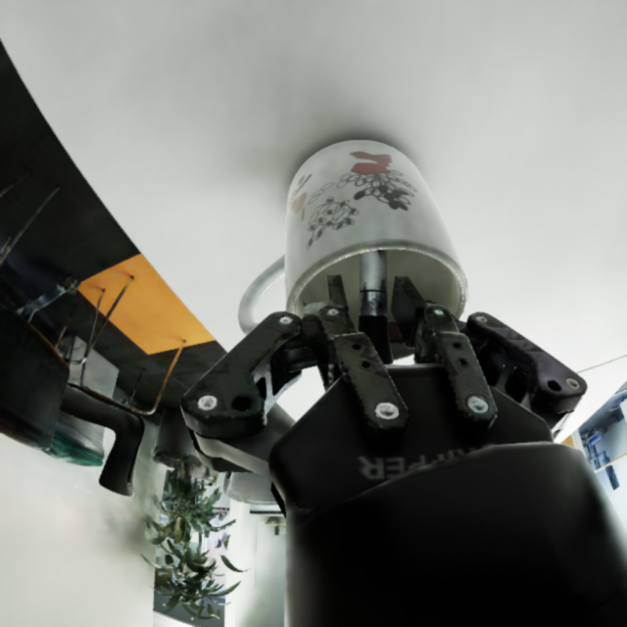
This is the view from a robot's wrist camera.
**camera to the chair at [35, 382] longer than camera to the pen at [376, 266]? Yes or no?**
yes

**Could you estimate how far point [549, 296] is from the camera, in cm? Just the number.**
29.0

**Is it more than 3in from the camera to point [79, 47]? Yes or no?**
yes

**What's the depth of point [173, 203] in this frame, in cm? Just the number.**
21.3

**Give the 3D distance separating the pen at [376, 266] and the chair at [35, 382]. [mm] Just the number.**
1105

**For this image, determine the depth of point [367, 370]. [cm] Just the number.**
8.8

